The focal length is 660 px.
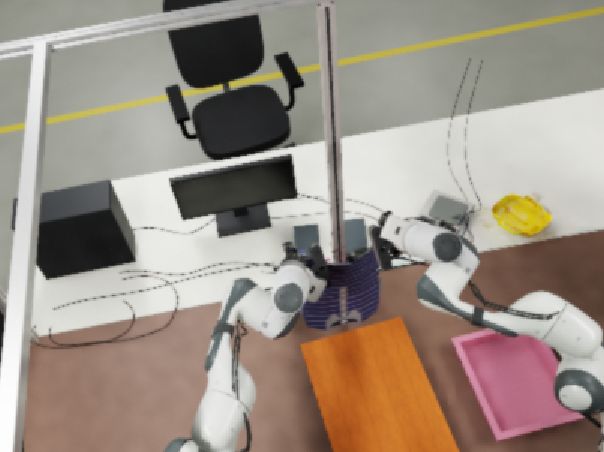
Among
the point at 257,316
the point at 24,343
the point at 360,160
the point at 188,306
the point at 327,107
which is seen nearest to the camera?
the point at 24,343

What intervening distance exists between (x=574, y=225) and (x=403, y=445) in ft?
3.748

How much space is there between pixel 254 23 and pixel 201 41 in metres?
0.279

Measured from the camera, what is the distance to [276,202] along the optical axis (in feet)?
9.047

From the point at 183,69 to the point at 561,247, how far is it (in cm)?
200.3

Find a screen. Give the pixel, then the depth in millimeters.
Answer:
[273,183], 2565 millimeters

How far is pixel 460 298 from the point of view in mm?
2403

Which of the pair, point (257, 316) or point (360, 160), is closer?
point (257, 316)

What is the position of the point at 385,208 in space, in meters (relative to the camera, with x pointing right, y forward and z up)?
(0.338, 2.693, 0.069)

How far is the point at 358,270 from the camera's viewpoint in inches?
80.53

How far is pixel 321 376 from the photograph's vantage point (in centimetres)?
216.1

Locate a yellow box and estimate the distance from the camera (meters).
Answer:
(531, 207), 2.612 meters

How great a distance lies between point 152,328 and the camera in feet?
7.937

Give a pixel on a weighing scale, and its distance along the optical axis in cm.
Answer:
(426, 208), 263.5 cm

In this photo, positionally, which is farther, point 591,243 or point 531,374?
point 591,243

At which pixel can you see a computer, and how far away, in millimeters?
(90, 225), 2402 millimeters

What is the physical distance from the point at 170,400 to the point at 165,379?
0.272 ft

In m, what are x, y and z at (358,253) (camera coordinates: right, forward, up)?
(0.215, 2.514, -0.106)

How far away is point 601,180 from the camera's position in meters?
2.699

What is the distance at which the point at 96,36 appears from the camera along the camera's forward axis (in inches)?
60.00

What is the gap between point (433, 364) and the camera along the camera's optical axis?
225.0cm
